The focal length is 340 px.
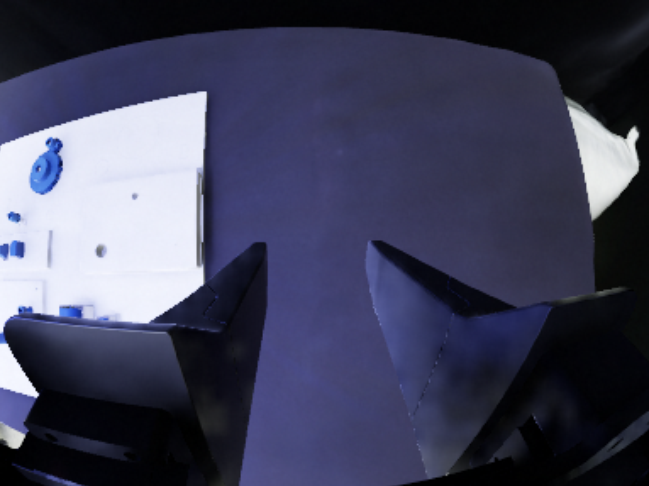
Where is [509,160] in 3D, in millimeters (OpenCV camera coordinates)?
(231, -100, 368)

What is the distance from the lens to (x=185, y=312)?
59mm

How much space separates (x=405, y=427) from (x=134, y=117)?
484 mm

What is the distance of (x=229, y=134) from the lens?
36.3 centimetres

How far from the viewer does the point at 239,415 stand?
66mm

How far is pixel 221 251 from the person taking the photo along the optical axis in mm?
340

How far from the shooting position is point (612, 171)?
23.36 inches

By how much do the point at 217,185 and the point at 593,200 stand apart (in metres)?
0.755

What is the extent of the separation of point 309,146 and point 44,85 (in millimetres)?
467

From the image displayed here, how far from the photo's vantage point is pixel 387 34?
0.395 metres

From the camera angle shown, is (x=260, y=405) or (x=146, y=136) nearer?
(x=260, y=405)

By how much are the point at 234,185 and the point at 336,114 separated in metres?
0.142

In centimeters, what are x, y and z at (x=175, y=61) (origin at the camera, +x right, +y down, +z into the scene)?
(-19.9, -24.8, 38.1)

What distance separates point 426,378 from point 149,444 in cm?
6.0

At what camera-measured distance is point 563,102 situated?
1.280 feet

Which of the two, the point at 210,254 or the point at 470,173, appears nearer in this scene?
the point at 210,254

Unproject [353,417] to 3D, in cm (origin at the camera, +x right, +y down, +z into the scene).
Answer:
(3.3, 17.9, 31.5)

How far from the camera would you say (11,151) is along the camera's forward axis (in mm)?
348

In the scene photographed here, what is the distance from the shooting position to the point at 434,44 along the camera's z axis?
395 millimetres

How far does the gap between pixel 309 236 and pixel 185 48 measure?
31.8 centimetres
